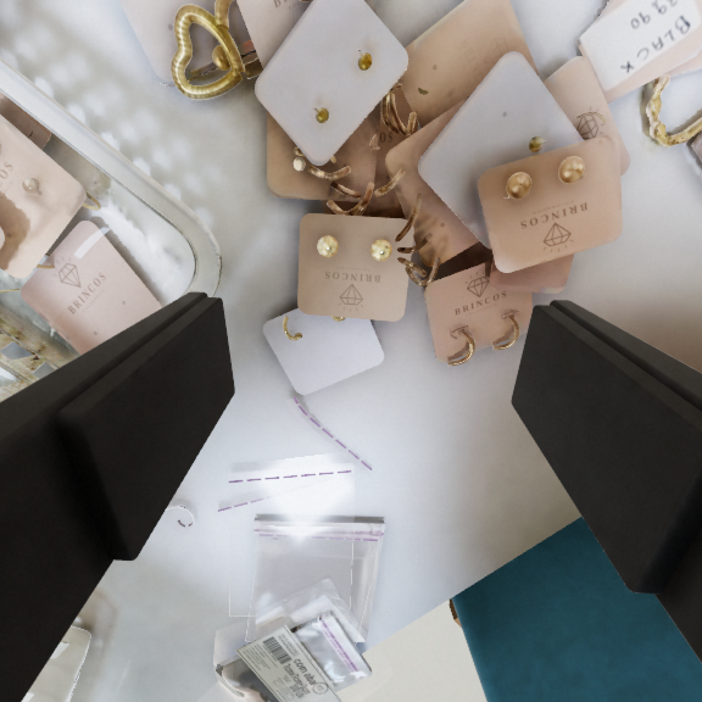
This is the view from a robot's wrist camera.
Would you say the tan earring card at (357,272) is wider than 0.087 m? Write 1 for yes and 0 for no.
0
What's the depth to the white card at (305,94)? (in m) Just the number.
0.140
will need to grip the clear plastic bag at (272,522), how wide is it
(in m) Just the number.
0.070
